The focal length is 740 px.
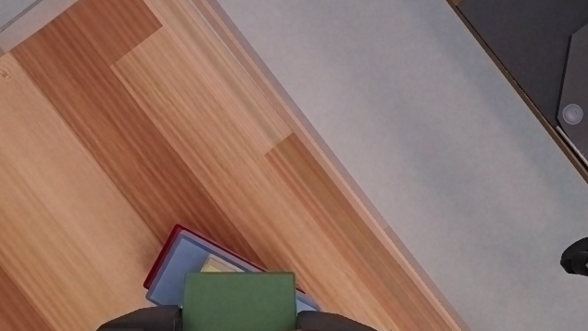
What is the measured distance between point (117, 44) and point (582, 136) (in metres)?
0.21

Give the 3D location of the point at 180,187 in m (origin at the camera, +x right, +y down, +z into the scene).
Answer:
(-0.051, 0.010, 0.325)

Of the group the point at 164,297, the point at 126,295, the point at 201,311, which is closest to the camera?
the point at 201,311

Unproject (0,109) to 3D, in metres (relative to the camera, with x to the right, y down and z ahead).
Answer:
(-0.129, -0.024, 0.317)

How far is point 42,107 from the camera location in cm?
31.9

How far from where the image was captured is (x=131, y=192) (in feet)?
1.06

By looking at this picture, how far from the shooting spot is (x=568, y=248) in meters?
0.90

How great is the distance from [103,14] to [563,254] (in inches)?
28.21

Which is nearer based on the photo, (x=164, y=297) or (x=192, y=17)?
(x=164, y=297)

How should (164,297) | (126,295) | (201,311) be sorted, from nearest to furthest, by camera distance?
(201,311)
(164,297)
(126,295)

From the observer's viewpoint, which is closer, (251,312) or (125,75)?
(251,312)

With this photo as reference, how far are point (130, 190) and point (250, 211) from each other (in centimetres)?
5.4

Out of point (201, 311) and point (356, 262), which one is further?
point (356, 262)

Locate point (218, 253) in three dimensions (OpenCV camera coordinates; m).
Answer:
(-0.028, 0.032, 0.269)

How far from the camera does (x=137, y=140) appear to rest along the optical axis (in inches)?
12.73

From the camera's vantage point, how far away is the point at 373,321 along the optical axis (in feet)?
1.09

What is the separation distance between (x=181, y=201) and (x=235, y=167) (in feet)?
0.09

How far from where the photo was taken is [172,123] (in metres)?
0.33

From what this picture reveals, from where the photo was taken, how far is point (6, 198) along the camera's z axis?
0.32 m

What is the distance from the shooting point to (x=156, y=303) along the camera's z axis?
26.5cm

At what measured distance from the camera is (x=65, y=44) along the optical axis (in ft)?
1.05

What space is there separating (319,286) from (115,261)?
0.299 feet
